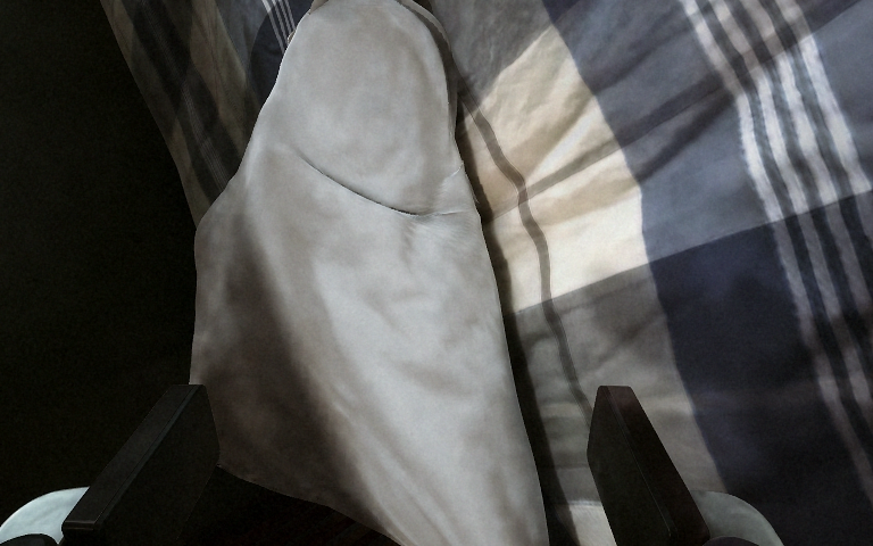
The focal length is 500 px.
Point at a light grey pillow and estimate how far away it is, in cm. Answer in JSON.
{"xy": [379, 298], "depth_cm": 35.0}
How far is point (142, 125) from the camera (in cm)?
115.7
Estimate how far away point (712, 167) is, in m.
0.251
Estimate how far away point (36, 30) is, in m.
1.093
